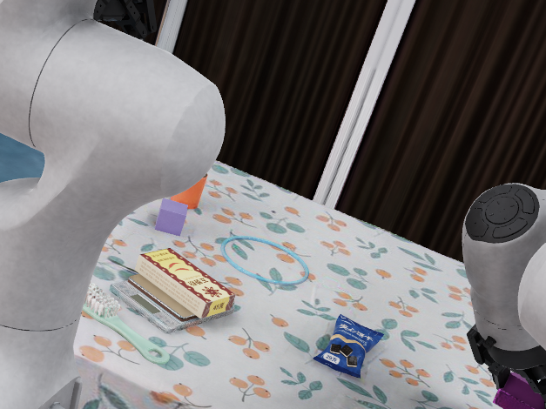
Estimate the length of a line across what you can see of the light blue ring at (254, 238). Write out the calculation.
True size ≈ 13.1 cm
Opposite edges: (221, 245), (308, 275)
Size in the image = √((308 − 221)² + (275 − 245)²) = 92 px
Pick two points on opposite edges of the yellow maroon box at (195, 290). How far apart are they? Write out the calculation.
True size ≈ 12.6 cm
Opposite edges: (143, 253), (225, 311)
Size in the image = √((225 − 143)² + (311 − 253)²) = 100 px
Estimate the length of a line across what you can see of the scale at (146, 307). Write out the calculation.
True size ≈ 12.9 cm
Opposite edges: (109, 291), (211, 320)
Size in the image = √((211 − 109)² + (320 − 291)²) = 106 px
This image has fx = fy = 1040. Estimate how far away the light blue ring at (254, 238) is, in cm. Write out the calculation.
Distance from the camera = focal length × true size ÷ size in the image = 1040 × 13.1 ÷ 92 = 148.1 cm
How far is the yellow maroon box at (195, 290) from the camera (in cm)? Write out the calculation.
Distance from the camera = focal length × true size ÷ size in the image = 1040 × 12.6 ÷ 100 = 131.0 cm
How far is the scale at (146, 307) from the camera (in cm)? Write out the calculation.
Distance from the camera = focal length × true size ÷ size in the image = 1040 × 12.9 ÷ 106 = 126.6 cm
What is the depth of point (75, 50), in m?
0.757
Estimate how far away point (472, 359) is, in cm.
142.1
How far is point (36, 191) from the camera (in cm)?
79.7
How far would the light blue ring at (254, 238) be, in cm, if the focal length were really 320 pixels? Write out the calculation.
Distance from the camera = focal length × true size ÷ size in the image = 320 × 13.1 ÷ 92 = 45.6 cm
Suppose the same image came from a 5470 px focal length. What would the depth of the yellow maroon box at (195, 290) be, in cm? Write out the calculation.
Distance from the camera = focal length × true size ÷ size in the image = 5470 × 12.6 ÷ 100 = 689.2 cm
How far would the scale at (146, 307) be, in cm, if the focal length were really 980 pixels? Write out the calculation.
Distance from the camera = focal length × true size ÷ size in the image = 980 × 12.9 ÷ 106 = 119.3 cm
